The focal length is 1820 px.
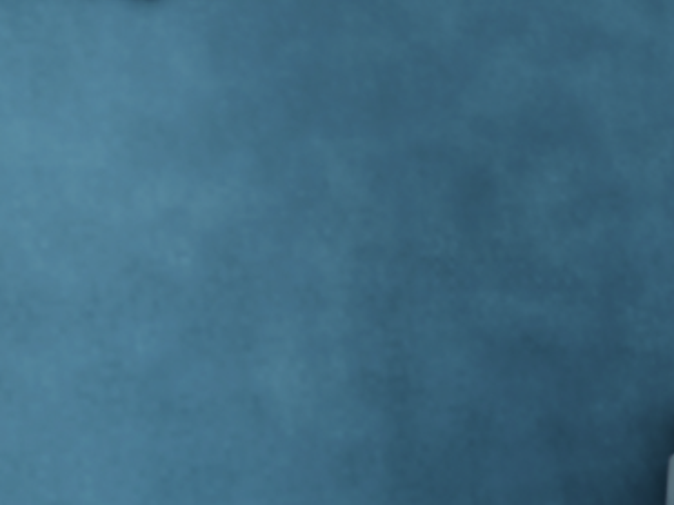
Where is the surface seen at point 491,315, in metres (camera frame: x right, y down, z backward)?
(0.044, 0.018, -0.521)

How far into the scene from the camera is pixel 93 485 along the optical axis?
470mm

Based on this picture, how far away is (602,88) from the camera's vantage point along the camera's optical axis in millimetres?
560

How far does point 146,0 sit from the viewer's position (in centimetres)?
52.2

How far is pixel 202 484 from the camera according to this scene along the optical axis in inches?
18.84

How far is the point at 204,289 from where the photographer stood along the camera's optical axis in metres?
0.498

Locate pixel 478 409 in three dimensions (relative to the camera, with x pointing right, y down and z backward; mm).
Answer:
(40, 44, -510)

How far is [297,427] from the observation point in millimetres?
492

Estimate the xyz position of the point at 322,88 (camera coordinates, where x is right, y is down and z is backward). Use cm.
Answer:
(-0.4, -4.8, -53.0)

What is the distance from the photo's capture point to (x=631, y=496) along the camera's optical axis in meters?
0.515

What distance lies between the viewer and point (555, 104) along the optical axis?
553 millimetres

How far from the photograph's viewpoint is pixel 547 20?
0.562 m
